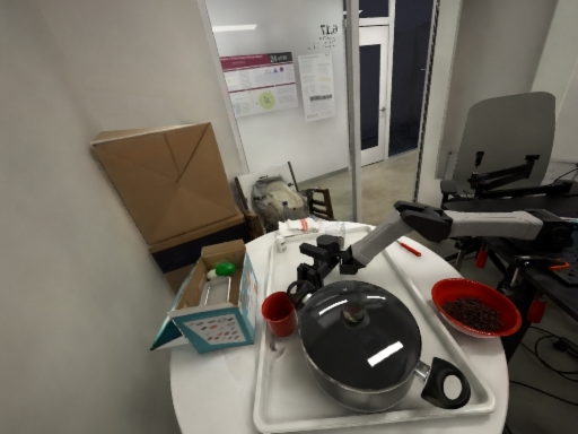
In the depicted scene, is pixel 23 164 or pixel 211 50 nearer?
pixel 23 164

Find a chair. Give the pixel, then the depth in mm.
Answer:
[281, 170], 1587 mm

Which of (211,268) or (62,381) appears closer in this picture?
(62,381)

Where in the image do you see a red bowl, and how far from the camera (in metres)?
(462, 289), 0.564 metres

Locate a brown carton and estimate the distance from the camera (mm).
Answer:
(164, 171), 1076 mm

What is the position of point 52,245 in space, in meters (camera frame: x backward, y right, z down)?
(-0.557, -0.638, 0.078)

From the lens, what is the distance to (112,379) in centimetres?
59.4

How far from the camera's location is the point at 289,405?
430mm

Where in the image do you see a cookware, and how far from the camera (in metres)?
[359, 338], 0.398 metres

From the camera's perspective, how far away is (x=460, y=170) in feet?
5.061

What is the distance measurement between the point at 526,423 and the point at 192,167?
1.894m

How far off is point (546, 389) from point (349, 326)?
4.202 ft

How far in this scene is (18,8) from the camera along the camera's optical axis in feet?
2.599

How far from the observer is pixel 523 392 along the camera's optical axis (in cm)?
93.1

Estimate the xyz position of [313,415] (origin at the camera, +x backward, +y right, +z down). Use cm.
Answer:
(-40.9, 4.8, 39.3)

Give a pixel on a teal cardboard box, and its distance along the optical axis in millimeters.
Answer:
[203, 335], 528 millimeters

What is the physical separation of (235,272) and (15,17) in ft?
4.025

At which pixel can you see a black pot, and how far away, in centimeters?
(435, 396), 32.3 centimeters

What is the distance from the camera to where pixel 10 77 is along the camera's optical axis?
2.056ft

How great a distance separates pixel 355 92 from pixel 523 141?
1.185 metres

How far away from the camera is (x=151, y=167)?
1046mm

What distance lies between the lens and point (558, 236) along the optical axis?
1.627 feet
